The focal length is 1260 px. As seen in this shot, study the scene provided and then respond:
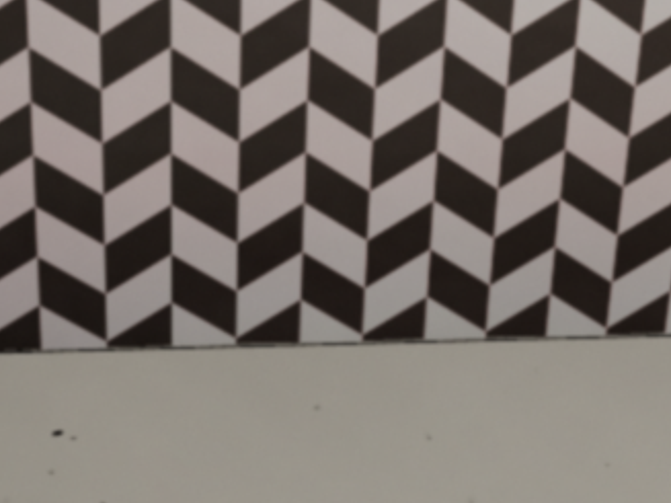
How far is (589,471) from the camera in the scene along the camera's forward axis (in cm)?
39.1

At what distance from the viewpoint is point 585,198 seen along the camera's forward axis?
19.61 inches

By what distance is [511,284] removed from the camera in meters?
0.507

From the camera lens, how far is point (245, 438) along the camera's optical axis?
0.399 m

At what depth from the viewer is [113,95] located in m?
0.454

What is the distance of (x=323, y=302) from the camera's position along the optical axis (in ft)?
1.633

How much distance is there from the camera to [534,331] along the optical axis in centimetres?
51.6

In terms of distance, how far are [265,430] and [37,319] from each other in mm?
125

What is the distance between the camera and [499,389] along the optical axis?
43.6cm

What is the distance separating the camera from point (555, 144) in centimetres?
48.8

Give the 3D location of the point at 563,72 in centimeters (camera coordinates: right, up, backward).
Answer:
(8.6, 6.7, -47.7)

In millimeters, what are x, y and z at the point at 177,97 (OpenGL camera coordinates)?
(-58, 56, -458)

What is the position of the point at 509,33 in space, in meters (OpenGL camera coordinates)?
(0.065, 0.081, -0.468)
